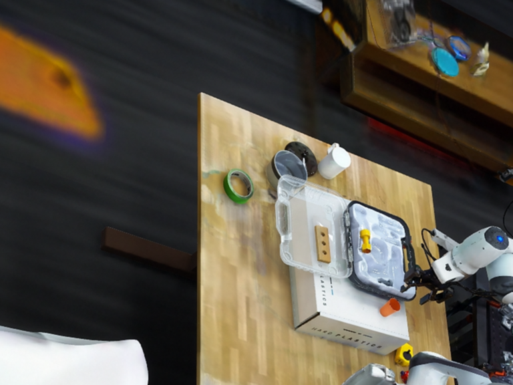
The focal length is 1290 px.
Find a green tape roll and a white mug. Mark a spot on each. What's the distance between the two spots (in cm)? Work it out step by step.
Green tape roll: pixel (244, 200), depth ≈ 372.1 cm
White mug: pixel (338, 162), depth ≈ 395.6 cm
Gap across the image ≈ 30.9 cm
Depth gap = 395.6 - 372.1 = 23.5 cm
Distance = sqrt(gap across the image^2 + depth gap^2) = sqrt(30.9^2 + 23.5^2) = 38.8 cm
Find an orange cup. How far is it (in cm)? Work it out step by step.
Position in the image: (389, 310)
Edges: (380, 312), (398, 302)
Apparent size = sqrt((398 - 380)^2 + (312 - 302)^2) = 21 px
True size ≈ 5.9 cm
Distance from the camera = focal length * true size / apparent size = 1290 * 5.9 / 21 = 362.4 cm
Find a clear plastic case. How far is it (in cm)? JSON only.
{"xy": [302, 221], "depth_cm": 367.8}
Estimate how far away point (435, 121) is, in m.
5.496
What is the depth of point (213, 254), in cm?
357.1
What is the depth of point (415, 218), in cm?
417.3
